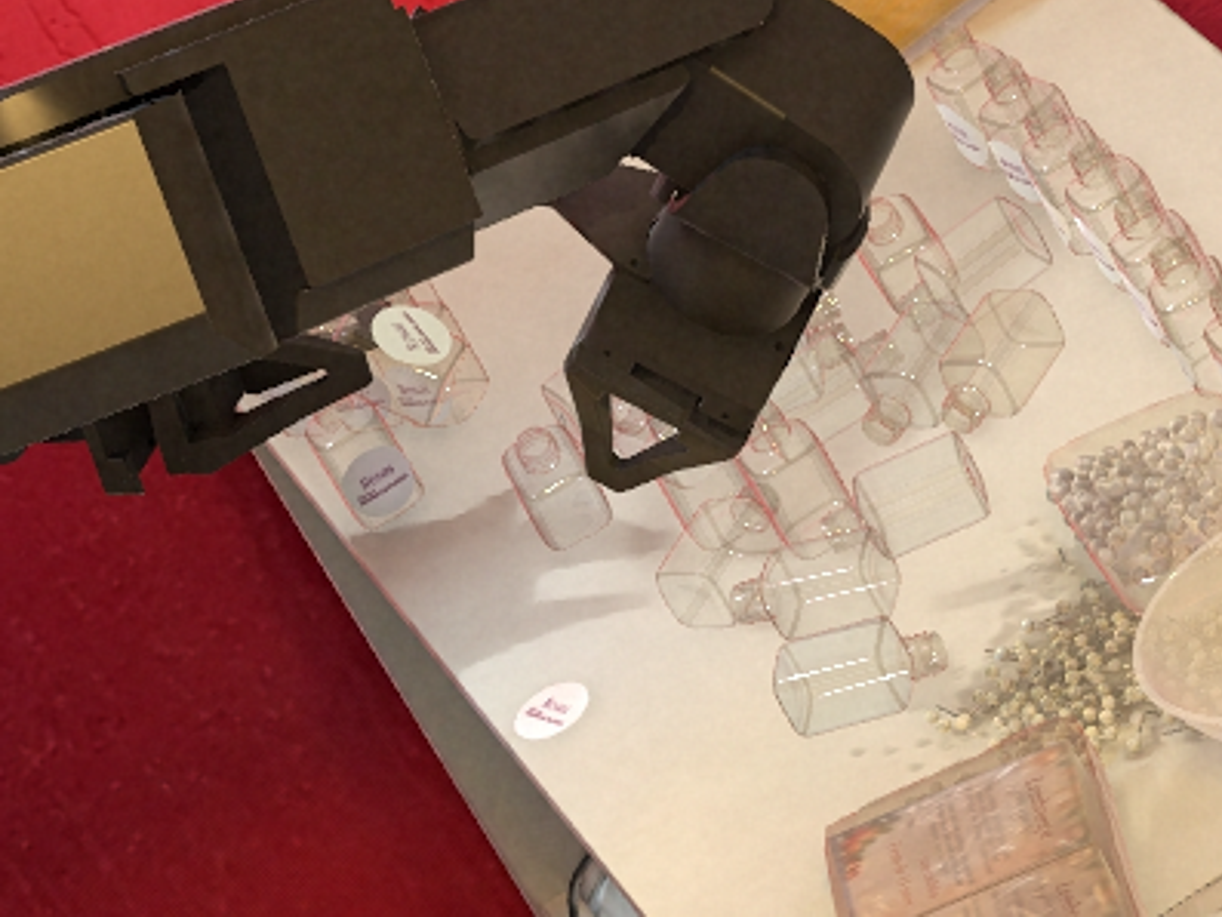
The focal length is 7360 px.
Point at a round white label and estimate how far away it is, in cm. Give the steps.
Position in the image: (401, 336)
Opposite edges: (372, 322), (448, 347)
Span in the image = sqrt((448 - 372)^2 + (347 - 322)^2) = 80 px
Actual span ≈ 2.9 cm
Depth = focal length * actual span / span in the image = 7360 * 2.9 / 80 = 266.8 cm
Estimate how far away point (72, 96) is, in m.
2.238
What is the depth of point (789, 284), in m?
2.483
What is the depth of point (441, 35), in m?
2.351
